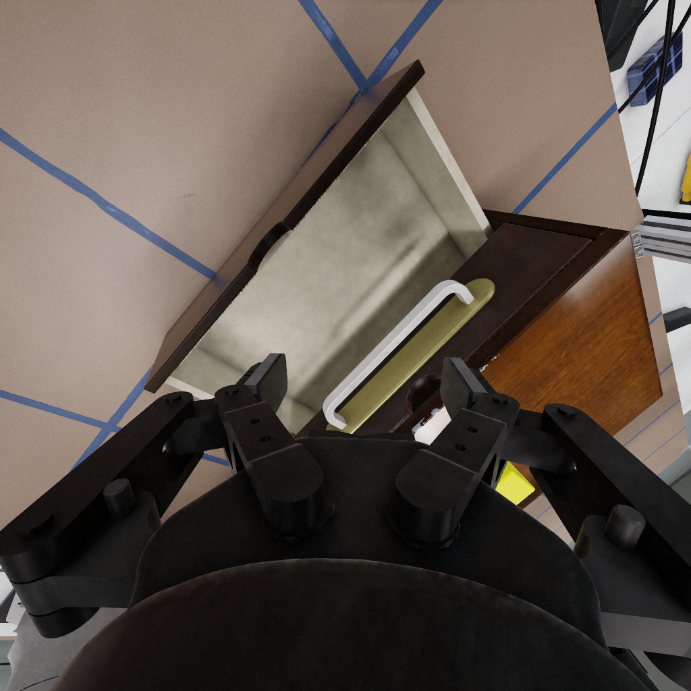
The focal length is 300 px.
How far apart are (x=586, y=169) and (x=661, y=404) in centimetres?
85.6

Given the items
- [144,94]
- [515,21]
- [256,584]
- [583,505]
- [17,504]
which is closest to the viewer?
[256,584]

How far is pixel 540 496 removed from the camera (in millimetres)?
922

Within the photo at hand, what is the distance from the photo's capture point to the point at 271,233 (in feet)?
0.795

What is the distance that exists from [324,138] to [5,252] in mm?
308

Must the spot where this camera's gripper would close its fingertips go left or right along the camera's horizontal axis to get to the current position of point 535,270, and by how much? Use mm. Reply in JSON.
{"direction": "right", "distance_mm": 138}

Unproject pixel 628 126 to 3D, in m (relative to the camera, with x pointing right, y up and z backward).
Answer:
(0.463, 0.359, -0.492)

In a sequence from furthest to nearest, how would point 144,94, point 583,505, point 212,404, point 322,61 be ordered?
1. point 322,61
2. point 144,94
3. point 212,404
4. point 583,505

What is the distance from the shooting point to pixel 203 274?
12.78 inches

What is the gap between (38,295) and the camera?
0.946 ft

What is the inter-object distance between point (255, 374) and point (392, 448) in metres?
0.068

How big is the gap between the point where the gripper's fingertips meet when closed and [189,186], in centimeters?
26.1

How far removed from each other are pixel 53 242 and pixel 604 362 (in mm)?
508

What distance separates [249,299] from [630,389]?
0.413 meters

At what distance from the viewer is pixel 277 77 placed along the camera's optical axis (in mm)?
267

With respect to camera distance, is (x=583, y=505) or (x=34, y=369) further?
(x=34, y=369)

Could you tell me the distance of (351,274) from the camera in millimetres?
363

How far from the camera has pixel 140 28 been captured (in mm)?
229

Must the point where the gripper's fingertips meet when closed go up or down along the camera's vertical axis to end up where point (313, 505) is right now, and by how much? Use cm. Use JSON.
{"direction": "down", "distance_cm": 1.8}

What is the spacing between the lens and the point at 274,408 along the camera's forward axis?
135 millimetres

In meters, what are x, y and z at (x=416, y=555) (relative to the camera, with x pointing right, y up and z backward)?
(0.013, -0.038, -0.054)

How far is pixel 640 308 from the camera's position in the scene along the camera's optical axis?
0.245m

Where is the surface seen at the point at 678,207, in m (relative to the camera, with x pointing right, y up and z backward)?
(0.686, 0.284, -0.619)

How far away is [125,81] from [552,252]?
0.361 metres

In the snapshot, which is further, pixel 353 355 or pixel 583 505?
pixel 353 355

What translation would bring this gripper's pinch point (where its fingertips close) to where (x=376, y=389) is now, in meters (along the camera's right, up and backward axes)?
(0.020, -0.028, -0.123)
